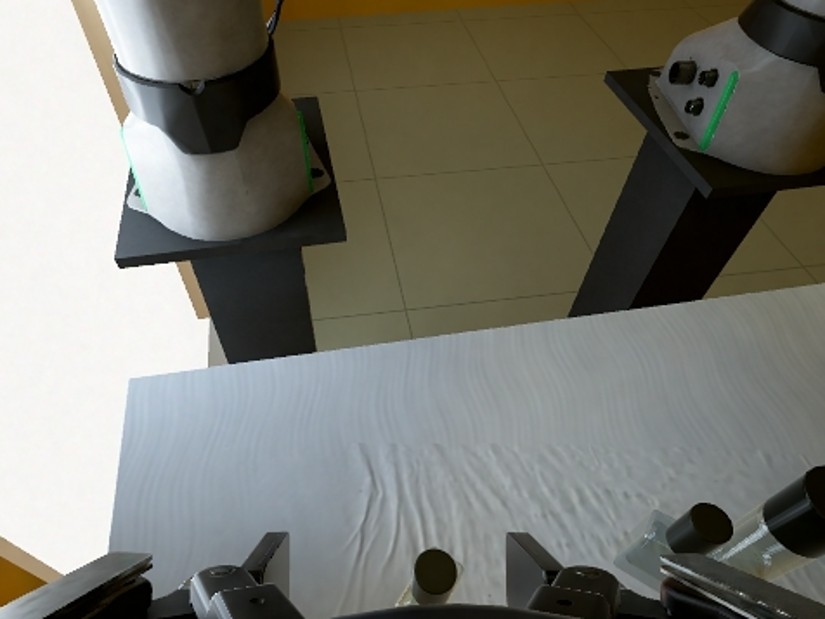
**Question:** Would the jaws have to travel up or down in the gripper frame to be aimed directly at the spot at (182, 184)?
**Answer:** Up.

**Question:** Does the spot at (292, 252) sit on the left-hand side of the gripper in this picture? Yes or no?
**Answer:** Yes.

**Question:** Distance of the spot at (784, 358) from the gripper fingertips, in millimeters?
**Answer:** About 390 mm.

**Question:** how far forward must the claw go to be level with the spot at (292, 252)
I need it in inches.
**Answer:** About 15.0 in.

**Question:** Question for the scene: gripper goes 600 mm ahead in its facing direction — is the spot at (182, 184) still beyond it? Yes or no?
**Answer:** No.

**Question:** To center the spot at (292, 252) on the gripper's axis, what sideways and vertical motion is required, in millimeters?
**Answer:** Left: 95 mm; up: 190 mm.

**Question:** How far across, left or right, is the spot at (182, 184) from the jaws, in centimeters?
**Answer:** Left: 16.2 cm.

